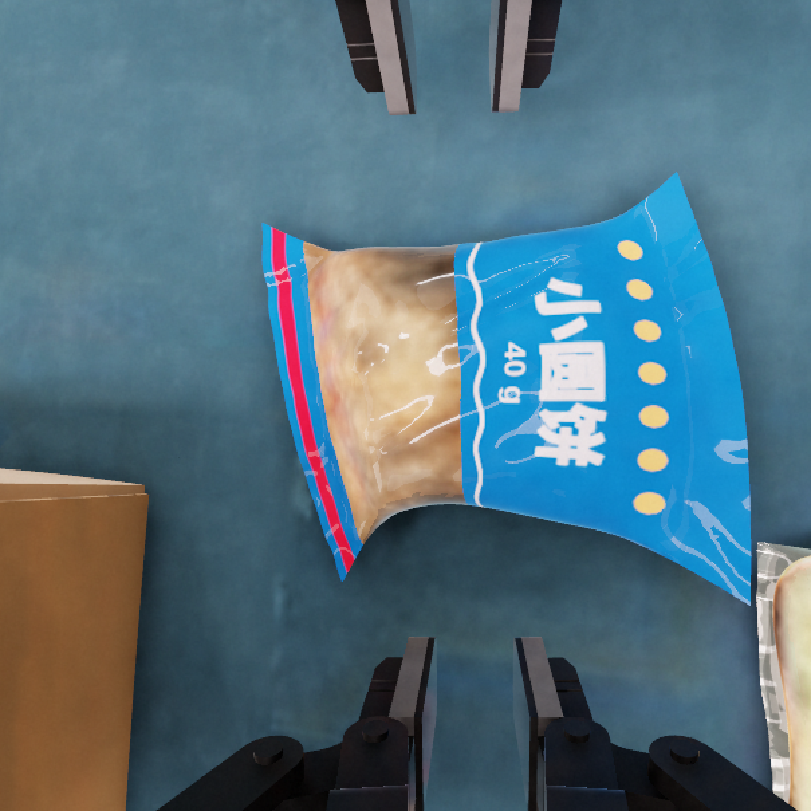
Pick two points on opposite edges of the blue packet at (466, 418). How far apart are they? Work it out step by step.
True size: about 13.3 cm
Opposite edges: (295, 440), (741, 385)
Size in the image = sqrt((741 - 295)^2 + (440 - 385)^2) = 449 px
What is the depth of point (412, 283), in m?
0.183
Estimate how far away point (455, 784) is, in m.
0.230
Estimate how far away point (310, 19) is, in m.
0.247
